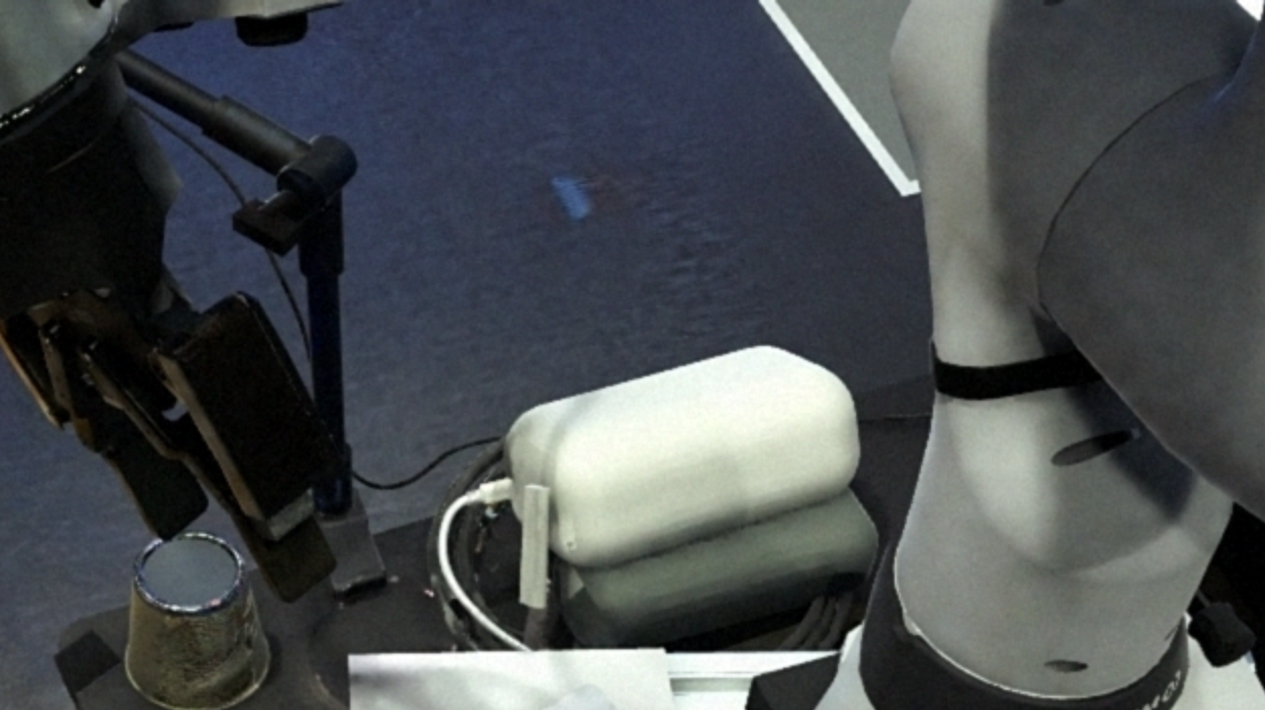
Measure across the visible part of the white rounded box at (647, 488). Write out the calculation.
Physical size ≈ 13.0 cm
Endpoints: (619, 384), (688, 634)
Size in the image = √((688 − 619)² + (634 − 384)²) = 259 px
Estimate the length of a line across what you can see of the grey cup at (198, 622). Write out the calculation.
Physical size ≈ 6.2 cm
Endpoints: (129, 622), (258, 622)
Size in the image = 258 − 129 = 129 px
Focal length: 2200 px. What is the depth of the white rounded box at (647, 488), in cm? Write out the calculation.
Distance from the camera = focal length × physical size / size in the image = 2200 × 13.0 / 259 = 110.4 cm
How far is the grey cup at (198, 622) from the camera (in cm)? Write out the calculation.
Distance from the camera = focal length × physical size / size in the image = 2200 × 6.2 / 129 = 105.7 cm
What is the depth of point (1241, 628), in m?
0.862
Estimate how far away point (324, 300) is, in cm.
102.8
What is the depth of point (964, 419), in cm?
77.8
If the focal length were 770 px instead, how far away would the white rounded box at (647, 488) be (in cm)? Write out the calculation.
Distance from the camera = focal length × physical size / size in the image = 770 × 13.0 / 259 = 38.6 cm
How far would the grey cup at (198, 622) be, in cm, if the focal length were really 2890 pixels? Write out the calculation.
Distance from the camera = focal length × physical size / size in the image = 2890 × 6.2 / 129 = 138.9 cm
